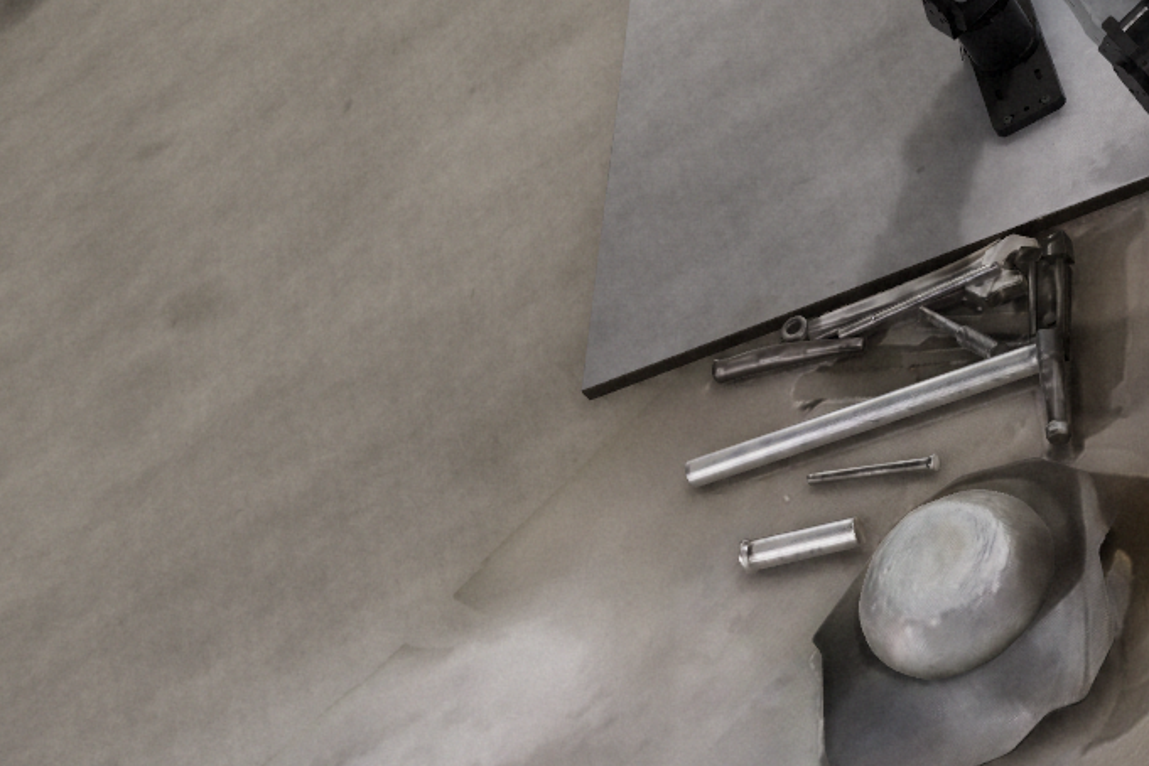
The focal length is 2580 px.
**Question:** How far is the dark grey sheet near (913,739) from me, looking through this camera? Report lengths in metres. Just the number.
**Answer:** 1.97

**Question:** Exceeds 0.3 m in width: the grey metal dome? Reply YES or NO.
**Answer:** NO

**Question:** Measure the straight-line distance from the short silver cylinder near (775,550) to the grey metal dome near (999,569). Report lengths in metres. Just the number.
**Answer:** 0.25

